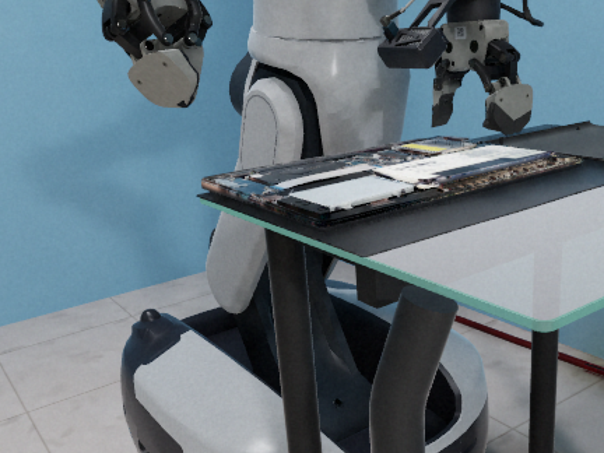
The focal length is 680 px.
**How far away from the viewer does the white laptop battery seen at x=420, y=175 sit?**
Estimated at 0.699 metres.

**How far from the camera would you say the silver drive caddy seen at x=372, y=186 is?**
About 0.684 metres.

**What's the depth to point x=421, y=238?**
Roughly 0.556 metres.

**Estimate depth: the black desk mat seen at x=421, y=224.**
0.596 metres or so.

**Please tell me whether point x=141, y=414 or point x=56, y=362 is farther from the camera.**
Point x=56, y=362 is further.

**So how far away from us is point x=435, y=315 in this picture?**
The depth is 0.472 metres.

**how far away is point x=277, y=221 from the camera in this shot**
Looks like 0.644 metres.

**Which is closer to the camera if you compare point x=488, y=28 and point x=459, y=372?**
Point x=488, y=28, it seems.

